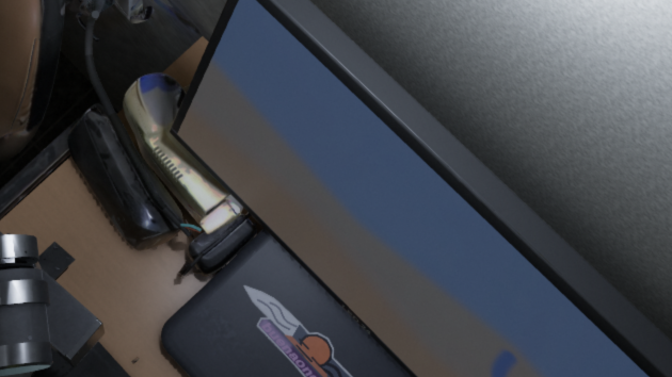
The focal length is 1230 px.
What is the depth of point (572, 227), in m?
0.993
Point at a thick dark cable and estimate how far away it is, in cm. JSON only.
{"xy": [93, 78], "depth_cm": 133.4}
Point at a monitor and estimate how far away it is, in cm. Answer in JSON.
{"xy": [552, 322], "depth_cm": 94.9}
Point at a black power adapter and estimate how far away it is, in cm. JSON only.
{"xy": [208, 265], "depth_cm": 129.4}
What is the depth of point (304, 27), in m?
0.968
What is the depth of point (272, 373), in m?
1.265
